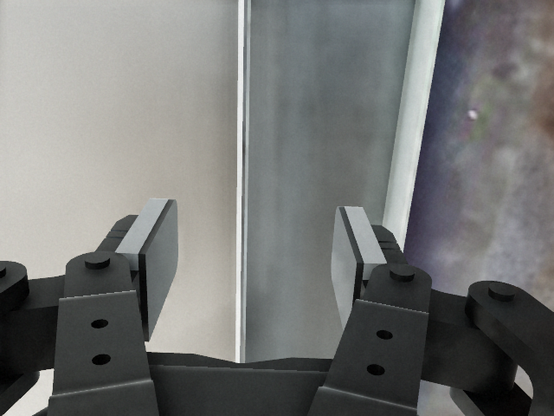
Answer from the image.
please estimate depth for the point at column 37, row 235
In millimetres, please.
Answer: 222 mm
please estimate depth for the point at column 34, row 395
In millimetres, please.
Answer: 254 mm
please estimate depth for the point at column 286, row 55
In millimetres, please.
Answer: 218 mm
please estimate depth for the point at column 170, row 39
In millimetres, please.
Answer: 189 mm
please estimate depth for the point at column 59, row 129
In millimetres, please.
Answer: 205 mm
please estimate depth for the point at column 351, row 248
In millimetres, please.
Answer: 129 mm
